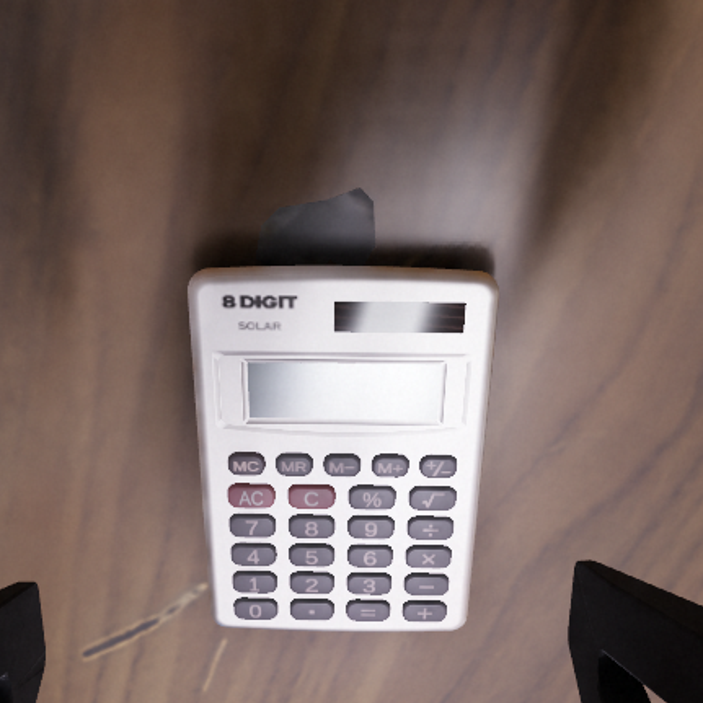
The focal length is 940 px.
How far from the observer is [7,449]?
196mm

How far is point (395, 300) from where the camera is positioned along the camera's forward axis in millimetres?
172

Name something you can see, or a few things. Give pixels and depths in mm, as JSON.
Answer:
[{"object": "calculator", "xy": [366, 491], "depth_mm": 191}]

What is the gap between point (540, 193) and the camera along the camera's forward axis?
0.561 feet

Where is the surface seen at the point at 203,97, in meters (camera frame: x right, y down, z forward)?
(-0.026, -0.044, 0.162)

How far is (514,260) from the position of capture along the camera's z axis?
0.177m

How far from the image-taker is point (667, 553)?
21.1cm

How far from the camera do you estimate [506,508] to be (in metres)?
0.205

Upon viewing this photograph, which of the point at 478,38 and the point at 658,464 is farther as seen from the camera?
the point at 658,464

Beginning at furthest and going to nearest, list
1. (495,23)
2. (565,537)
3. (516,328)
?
(565,537) → (516,328) → (495,23)

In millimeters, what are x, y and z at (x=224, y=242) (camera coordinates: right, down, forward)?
(-24, -20, 175)

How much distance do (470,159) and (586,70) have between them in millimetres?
24

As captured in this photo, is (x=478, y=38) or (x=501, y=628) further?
(x=501, y=628)

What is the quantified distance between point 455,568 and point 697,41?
0.370ft

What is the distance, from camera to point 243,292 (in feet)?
0.562

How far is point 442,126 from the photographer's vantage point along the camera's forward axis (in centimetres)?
16.5

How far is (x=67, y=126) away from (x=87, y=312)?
3.6 cm

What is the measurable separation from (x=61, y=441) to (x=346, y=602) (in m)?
0.070
